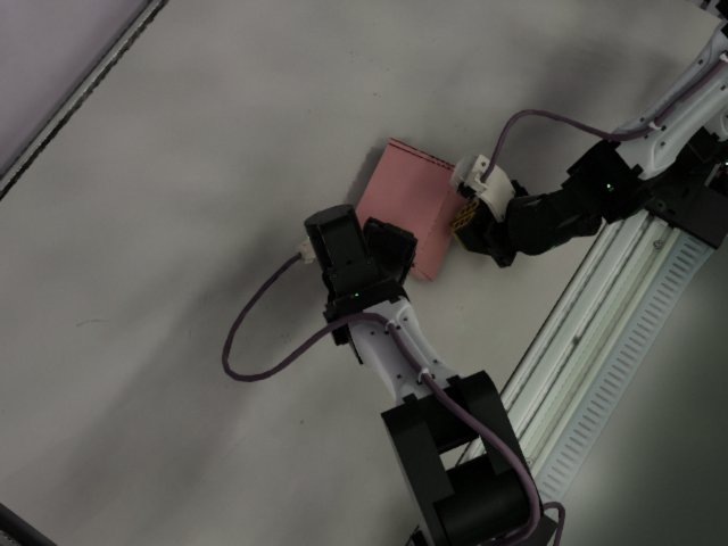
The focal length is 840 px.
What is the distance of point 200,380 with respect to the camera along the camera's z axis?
1085 mm

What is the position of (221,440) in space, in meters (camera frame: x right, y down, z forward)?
(-0.180, 0.211, 1.064)

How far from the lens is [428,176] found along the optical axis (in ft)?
3.67

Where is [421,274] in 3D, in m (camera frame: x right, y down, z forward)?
(0.075, 0.002, 1.100)

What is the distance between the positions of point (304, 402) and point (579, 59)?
0.62 m

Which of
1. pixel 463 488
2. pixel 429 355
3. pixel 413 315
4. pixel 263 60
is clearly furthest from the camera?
pixel 263 60

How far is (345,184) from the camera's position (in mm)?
1160

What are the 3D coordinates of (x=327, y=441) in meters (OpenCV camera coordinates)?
(-0.047, 0.213, 1.064)

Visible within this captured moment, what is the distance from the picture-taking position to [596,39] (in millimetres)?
1224

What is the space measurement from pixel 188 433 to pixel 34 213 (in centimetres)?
37.2

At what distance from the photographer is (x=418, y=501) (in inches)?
24.97

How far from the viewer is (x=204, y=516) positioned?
103.8 centimetres

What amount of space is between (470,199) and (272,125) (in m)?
0.33

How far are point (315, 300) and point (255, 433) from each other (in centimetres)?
18.8

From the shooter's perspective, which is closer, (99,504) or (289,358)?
(289,358)

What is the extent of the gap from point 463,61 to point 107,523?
78.4 cm

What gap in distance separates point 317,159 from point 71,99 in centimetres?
37.3

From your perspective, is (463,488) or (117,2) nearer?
(463,488)

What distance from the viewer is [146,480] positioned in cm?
105.0

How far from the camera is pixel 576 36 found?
1.23 m

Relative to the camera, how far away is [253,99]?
47.09 inches

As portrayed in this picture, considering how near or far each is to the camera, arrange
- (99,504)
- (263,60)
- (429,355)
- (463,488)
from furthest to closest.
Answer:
1. (263,60)
2. (99,504)
3. (429,355)
4. (463,488)

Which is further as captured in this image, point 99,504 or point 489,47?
point 489,47
